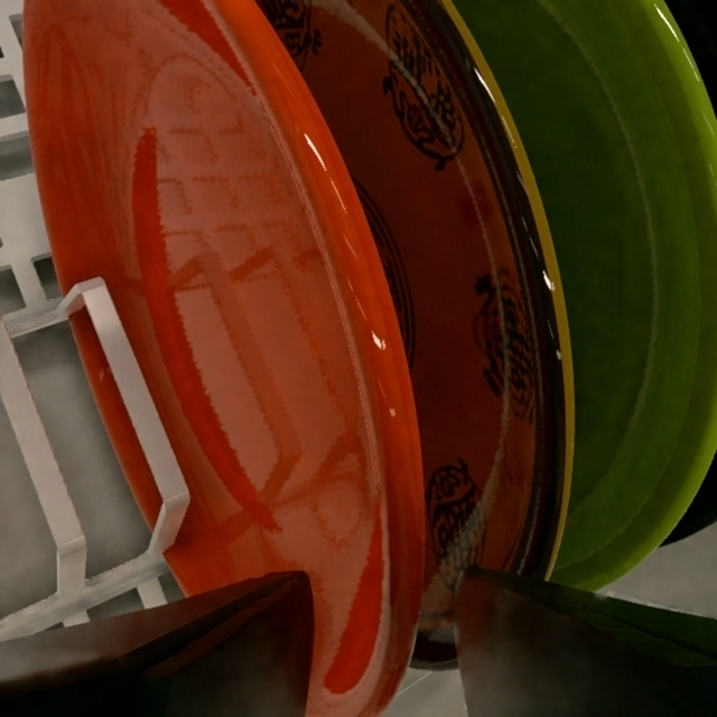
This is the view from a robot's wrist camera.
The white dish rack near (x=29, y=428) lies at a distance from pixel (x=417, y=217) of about 10 centimetres.
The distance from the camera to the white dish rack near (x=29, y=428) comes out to 15 centimetres.
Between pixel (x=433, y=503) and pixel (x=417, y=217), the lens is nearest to pixel (x=417, y=217).
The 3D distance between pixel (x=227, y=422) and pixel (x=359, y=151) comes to 7 centimetres.
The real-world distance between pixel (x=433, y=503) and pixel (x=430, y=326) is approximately 4 centimetres.
